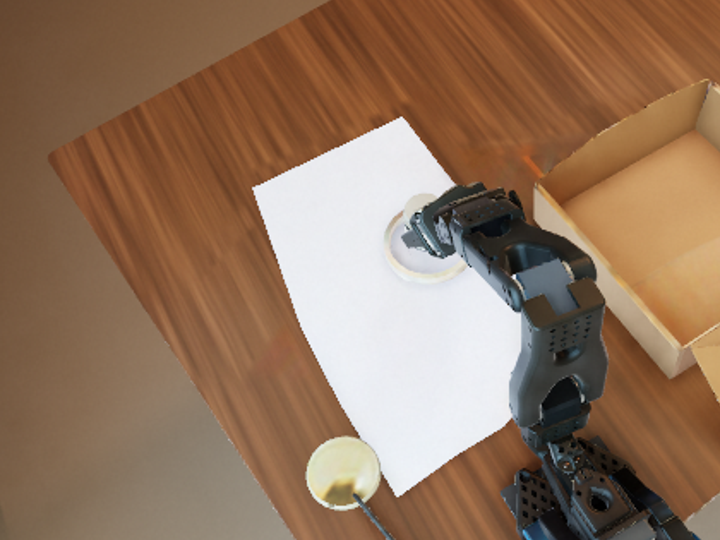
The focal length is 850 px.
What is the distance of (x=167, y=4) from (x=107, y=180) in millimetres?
1434

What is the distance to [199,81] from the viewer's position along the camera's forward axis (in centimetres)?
102.2

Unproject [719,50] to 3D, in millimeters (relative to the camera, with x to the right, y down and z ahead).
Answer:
(400, -245, 939)

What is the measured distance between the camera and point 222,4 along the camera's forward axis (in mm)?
2230

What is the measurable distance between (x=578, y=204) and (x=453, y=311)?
0.571ft

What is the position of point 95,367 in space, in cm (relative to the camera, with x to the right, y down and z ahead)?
(-51.9, 19.4, 171.6)

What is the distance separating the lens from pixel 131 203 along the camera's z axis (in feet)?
3.081

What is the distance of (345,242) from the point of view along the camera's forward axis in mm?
870

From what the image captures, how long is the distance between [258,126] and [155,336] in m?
0.868

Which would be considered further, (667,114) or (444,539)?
(667,114)

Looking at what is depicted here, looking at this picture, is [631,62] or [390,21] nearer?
[631,62]

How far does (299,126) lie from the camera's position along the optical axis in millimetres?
964

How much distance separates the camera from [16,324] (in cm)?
179.8

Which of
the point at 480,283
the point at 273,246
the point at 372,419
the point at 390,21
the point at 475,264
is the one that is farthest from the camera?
the point at 390,21

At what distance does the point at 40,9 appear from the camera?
7.581 ft

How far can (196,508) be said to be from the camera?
1530 millimetres

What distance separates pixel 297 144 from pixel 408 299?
23.7 centimetres
